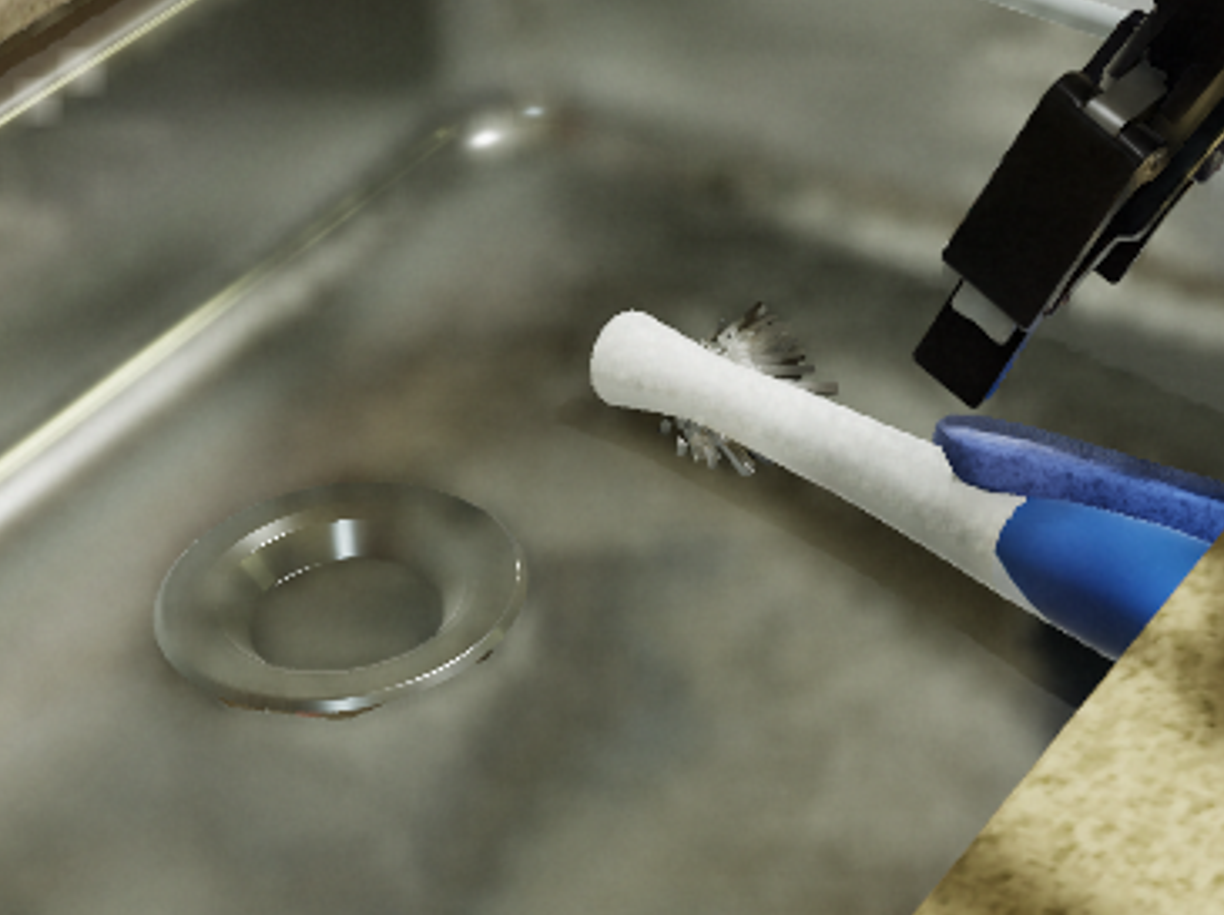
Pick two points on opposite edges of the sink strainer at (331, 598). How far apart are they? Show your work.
Actual size ≈ 11.2 cm
Endpoints: (158, 598), (526, 598)
Size in the image = 526 - 158 = 368 px
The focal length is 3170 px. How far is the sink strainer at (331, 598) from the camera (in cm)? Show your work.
Distance from the camera = focal length * actual size / size in the image = 3170 * 11.2 / 368 = 96.5 cm
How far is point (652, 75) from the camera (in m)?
1.146
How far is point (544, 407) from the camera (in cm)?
104.5
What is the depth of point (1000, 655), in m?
0.937
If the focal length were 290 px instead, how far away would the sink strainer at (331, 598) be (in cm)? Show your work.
Distance from the camera = focal length * actual size / size in the image = 290 * 11.2 / 368 = 8.8 cm
